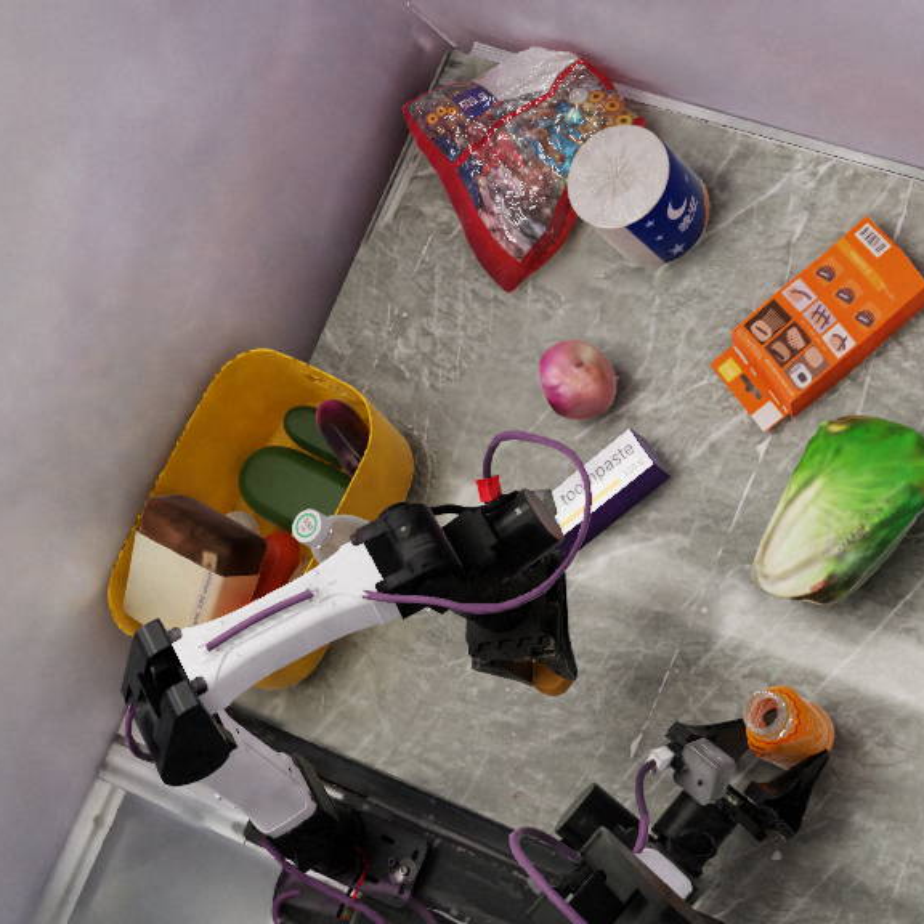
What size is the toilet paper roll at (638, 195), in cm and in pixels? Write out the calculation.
Physical size ≈ 14.7 cm
Endpoints: (585, 142), (691, 248)
Apparent size = sqrt((691 - 585)^2 + (248 - 142)^2) = 150 px
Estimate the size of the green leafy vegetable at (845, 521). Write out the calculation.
Physical size ≈ 17.8 cm
Endpoints: (805, 601), (895, 422)
Apparent size = sqrt((895 - 805)^2 + (601 - 422)^2) = 200 px
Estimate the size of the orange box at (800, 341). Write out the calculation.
Physical size ≈ 20.7 cm
Endpoints: (736, 397), (904, 254)
Apparent size = sqrt((904 - 736)^2 + (397 - 254)^2) = 221 px
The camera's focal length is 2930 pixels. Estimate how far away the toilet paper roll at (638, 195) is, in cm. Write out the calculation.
Distance from the camera = focal length * physical size / apparent size = 2930 * 14.7 / 150 = 287.1 cm
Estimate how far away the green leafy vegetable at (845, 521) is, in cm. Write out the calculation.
Distance from the camera = focal length * physical size / apparent size = 2930 * 17.8 / 200 = 260.8 cm
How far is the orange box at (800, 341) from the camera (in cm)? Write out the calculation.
Distance from the camera = focal length * physical size / apparent size = 2930 * 20.7 / 221 = 274.4 cm
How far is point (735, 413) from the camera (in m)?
2.774
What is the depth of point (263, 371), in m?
2.925
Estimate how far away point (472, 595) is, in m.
2.491
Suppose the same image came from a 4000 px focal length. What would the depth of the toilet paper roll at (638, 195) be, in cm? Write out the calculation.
Distance from the camera = focal length * physical size / apparent size = 4000 * 14.7 / 150 = 392.0 cm
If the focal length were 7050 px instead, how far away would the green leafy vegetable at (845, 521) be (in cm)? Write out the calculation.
Distance from the camera = focal length * physical size / apparent size = 7050 * 17.8 / 200 = 627.5 cm
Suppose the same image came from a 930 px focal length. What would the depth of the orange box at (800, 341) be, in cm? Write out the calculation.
Distance from the camera = focal length * physical size / apparent size = 930 * 20.7 / 221 = 87.1 cm
